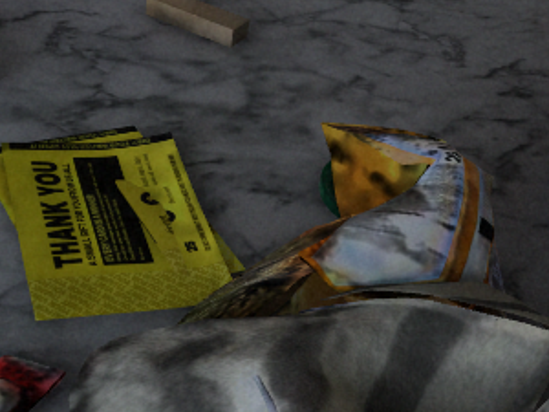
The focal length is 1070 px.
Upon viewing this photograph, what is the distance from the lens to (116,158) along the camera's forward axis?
0.638m

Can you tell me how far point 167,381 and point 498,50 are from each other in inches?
20.28

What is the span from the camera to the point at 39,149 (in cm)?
62.8

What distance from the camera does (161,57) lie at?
2.478 ft

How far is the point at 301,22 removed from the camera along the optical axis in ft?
2.743

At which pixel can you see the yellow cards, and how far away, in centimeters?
(83, 275), 54.8 centimeters

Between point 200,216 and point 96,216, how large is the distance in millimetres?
58

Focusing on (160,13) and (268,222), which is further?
(160,13)

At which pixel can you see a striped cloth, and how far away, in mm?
(436, 385), 456 mm

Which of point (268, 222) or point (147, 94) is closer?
point (268, 222)

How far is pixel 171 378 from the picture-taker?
1.405 feet

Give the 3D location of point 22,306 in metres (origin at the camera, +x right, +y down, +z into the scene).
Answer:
(-0.124, 0.049, 0.526)

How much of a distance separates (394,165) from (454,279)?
0.235ft

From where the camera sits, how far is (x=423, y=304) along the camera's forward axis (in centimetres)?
47.0

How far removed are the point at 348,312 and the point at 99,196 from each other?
0.193 m

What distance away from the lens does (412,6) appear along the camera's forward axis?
35.23 inches

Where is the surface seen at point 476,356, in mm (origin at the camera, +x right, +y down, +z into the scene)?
(86, 64, 457)

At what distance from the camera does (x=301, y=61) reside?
2.568 ft
